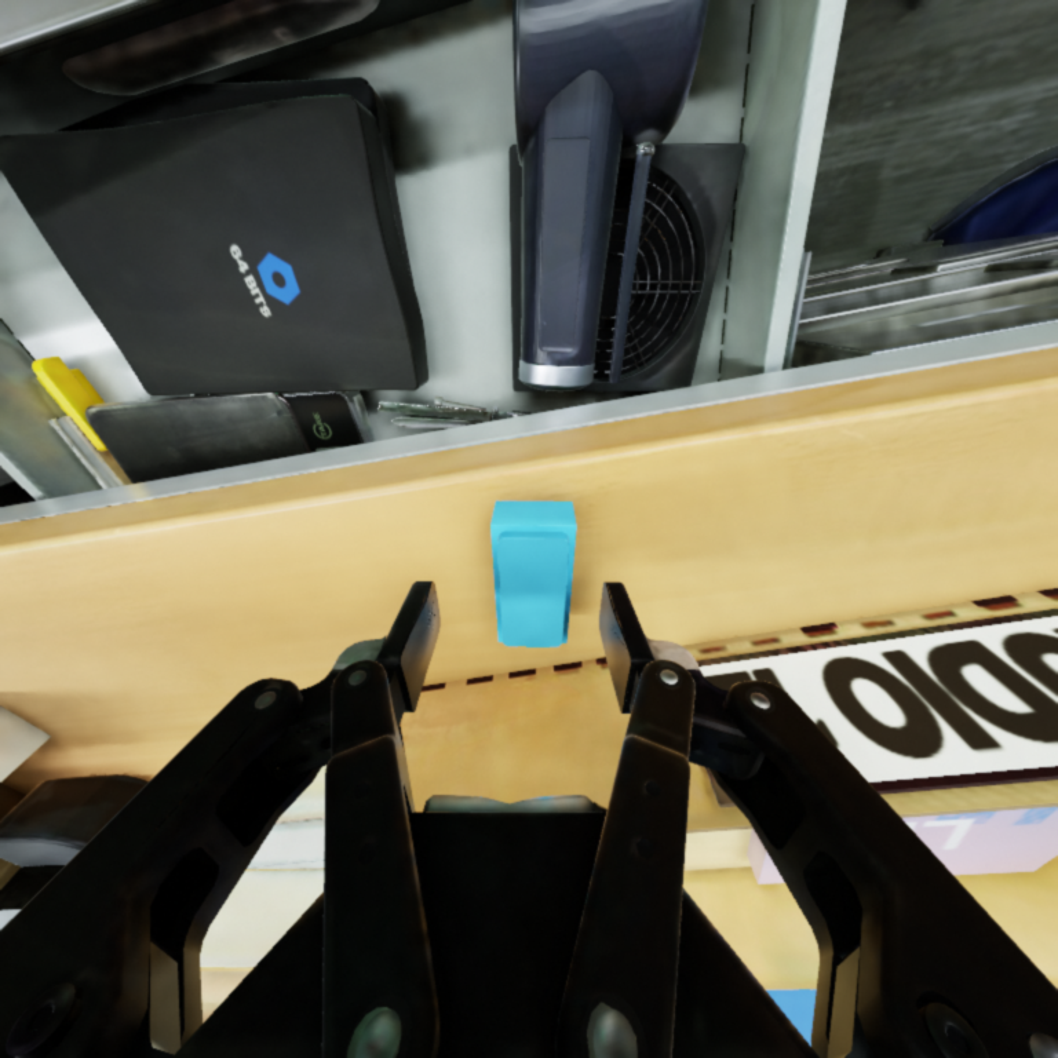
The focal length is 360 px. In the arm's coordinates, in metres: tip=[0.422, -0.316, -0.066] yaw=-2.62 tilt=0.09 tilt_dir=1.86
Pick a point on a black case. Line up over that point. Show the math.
Black case: pixel (203, 223)
Going straight down, the gripper lands at: (520, 582)
Offset right in the image ~ -0.177 m
Offset up in the image ~ 0.128 m
Image right, in the arm's axes = (cos(yaw), sin(yaw)) = (cos(-2.62), sin(-2.62)) = (-0.867, -0.498)
Image up, in the arm's axes = (-sin(yaw), cos(yaw)) = (0.498, -0.867)
Move = offset right * image right + offset up * image up = -0.177 * (-0.867, -0.498) + 0.128 * (0.498, -0.867) = (0.217, -0.023) m
New position = tip + move = (0.422, -0.316) + (0.217, -0.023) = (0.639, -0.339) m
Distance to move = sqrt(0.217**2 + (-0.023)**2) = 0.218 m
Lined up to begin with (within 0.02 m)? 0.218 >= 0.02, so no
